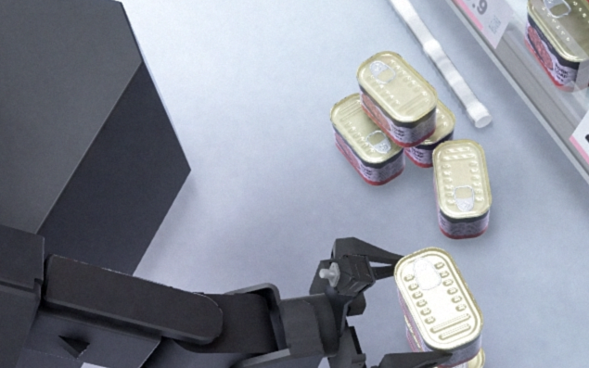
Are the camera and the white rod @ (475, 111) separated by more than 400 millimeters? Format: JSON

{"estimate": true}

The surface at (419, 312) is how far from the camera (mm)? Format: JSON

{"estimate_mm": 833}

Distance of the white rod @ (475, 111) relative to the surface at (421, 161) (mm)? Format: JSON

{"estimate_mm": 90}

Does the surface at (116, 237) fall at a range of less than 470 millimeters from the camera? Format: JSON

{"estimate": false}

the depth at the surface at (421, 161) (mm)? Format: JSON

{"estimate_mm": 1093}

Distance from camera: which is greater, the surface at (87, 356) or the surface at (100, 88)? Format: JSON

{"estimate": "surface at (100, 88)"}

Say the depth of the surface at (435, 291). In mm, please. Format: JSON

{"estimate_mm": 841}

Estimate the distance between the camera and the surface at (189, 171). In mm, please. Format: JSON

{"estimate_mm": 1097}

